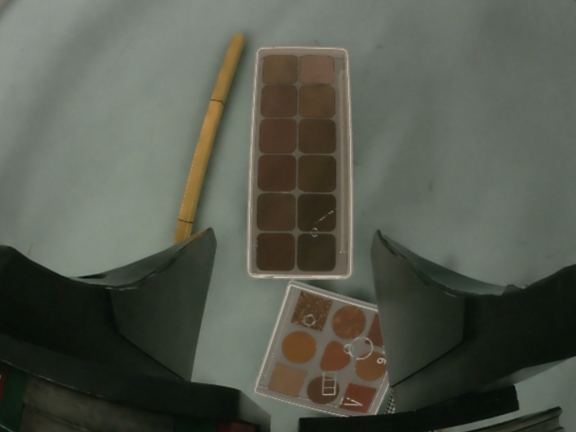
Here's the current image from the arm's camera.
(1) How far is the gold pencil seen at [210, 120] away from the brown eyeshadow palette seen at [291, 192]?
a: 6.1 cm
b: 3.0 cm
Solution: a: 6.1 cm
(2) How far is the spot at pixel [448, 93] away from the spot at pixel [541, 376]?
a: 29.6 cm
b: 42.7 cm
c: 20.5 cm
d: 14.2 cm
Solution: c: 20.5 cm
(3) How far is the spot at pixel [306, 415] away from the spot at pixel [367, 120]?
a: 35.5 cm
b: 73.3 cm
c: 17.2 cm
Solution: c: 17.2 cm
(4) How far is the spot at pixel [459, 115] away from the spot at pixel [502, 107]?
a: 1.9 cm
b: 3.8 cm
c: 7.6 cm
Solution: b: 3.8 cm
